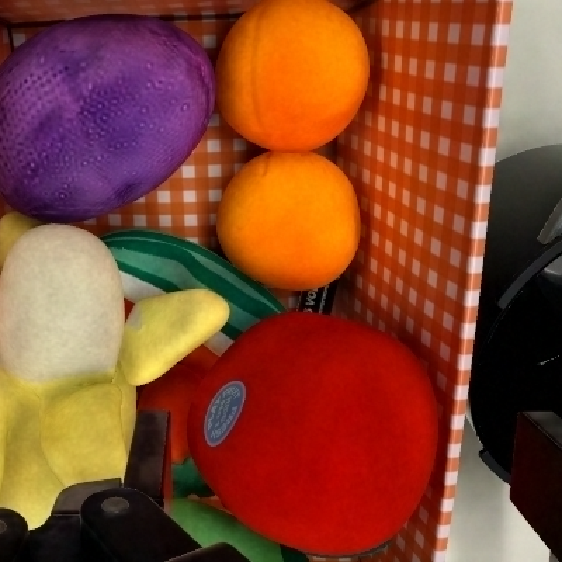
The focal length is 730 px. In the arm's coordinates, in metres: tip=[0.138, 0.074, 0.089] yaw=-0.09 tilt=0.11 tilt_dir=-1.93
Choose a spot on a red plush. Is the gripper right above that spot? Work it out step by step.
Red plush: pixel (290, 402)
Going straight down, the gripper lands at: (288, 276)
Error right in the picture ≈ -0.004 m
Error up in the picture ≈ -0.018 m
Picture right, in the arm's axes = (cos(yaw), sin(yaw)) = (cos(-0.09), sin(-0.09)) = (0.996, -0.090)
Picture up, in the arm's axes = (-sin(yaw), cos(yaw)) = (0.090, 0.996)
Move = error right · picture right + error up · picture up = -0.004 · (0.996, -0.090) + (-0.018) · (0.090, 0.996) = (-0.006, -0.018) m
New position = tip + move = (0.138, 0.074) + (-0.006, -0.018) = (0.132, 0.056) m
Distance to move = √((-0.006)² + (-0.018)²) = 0.019 m
Lined up (within 0.02 m)? 0.019 < 0.02, so yes
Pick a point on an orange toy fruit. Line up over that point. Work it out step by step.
Orange toy fruit: pixel (292, 49)
Going straight down, the gripper lands at: (288, 276)
Error right in the picture ≈ -0.002 m
Error up in the picture ≈ 0.080 m
Picture right, in the arm's axes = (cos(yaw), sin(yaw)) = (cos(-0.09), sin(-0.09)) = (0.996, -0.090)
Picture up, in the arm's axes = (-sin(yaw), cos(yaw)) = (0.090, 0.996)
Move = error right · picture right + error up · picture up = -0.002 · (0.996, -0.090) + 0.080 · (0.090, 0.996) = (0.005, 0.080) m
New position = tip + move = (0.138, 0.074) + (0.005, 0.080) = (0.143, 0.154) m
Distance to move = √(0.005² + 0.080²) = 0.080 m
Lined up before the move (within 0.02 m)? 0.080 ≥ 0.02, so no
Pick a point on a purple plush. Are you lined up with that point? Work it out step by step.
Purple plush: pixel (80, 83)
Going straight down, the gripper lands at: (288, 276)
Error right in the picture ≈ -0.070 m
Error up in the picture ≈ 0.072 m
Picture right, in the arm's axes = (cos(yaw), sin(yaw)) = (cos(-0.09), sin(-0.09)) = (0.996, -0.090)
Picture up, in the arm's axes = (-sin(yaw), cos(yaw)) = (0.090, 0.996)
Move = error right · picture right + error up · picture up = -0.070 · (0.996, -0.090) + 0.072 · (0.090, 0.996) = (-0.063, 0.078) m
New position = tip + move = (0.138, 0.074) + (-0.063, 0.078) = (0.075, 0.152) m
Distance to move = √((-0.063)² + 0.078²) = 0.100 m
Lined up (within 0.02 m)? 0.100 ≥ 0.02, so no
